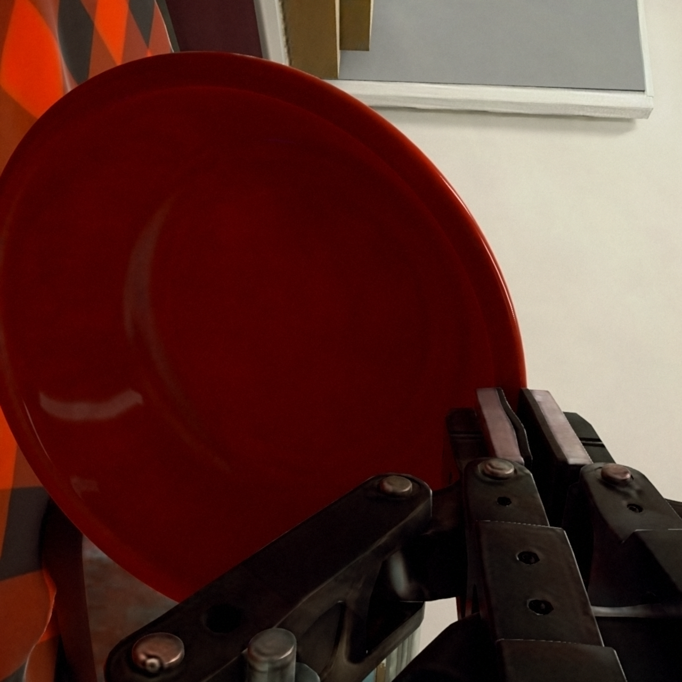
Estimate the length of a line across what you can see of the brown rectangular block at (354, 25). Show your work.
Physical size ≈ 4.8 cm
Endpoints: (339, 25), (371, 25)
Size in the image = 371 - 339 = 32 px
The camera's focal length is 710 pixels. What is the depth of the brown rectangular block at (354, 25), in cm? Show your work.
Distance from the camera = focal length × physical size / size in the image = 710 × 4.8 / 32 = 106.5 cm
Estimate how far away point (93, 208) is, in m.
0.219
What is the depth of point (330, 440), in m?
0.243
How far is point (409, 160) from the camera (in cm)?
15.2
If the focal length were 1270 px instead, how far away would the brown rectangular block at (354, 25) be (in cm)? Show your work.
Distance from the camera = focal length × physical size / size in the image = 1270 × 4.8 / 32 = 190.5 cm
